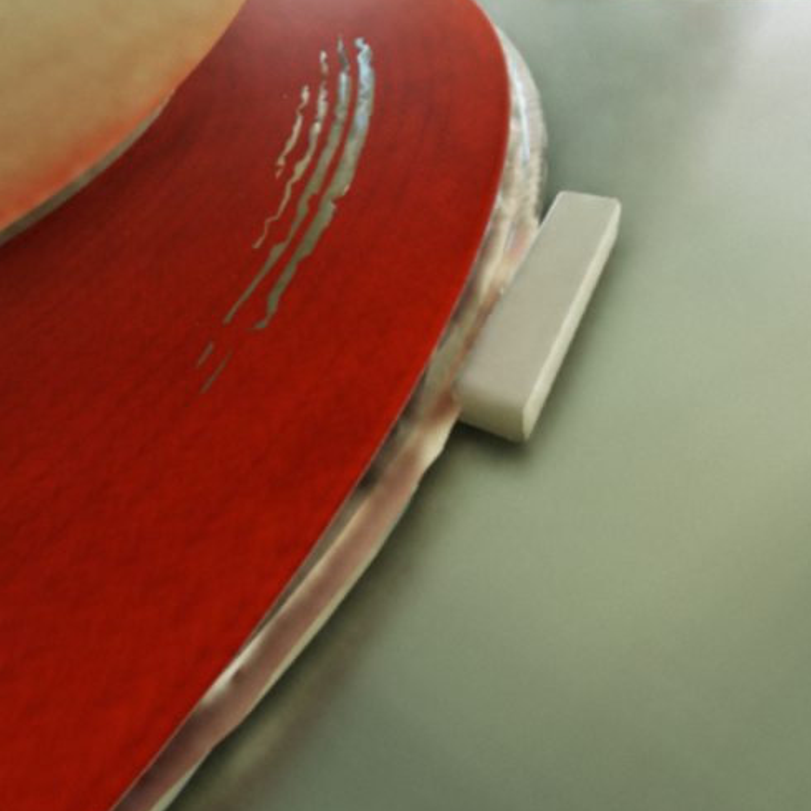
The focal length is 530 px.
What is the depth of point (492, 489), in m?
0.07
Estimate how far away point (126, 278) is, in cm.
9.4
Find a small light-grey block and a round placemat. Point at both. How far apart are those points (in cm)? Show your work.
Small light-grey block: pixel (570, 265), depth ≈ 8.3 cm
Round placemat: pixel (358, 139), depth ≈ 10.8 cm
Offset across the image ≈ 4.6 cm
Depth offset = 10.8 − 8.3 = 2.5 cm
Distance = √(offset across the image² + depth offset²) = √(4.6² + 2.5²) = 5.2 cm
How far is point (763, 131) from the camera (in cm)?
11.4
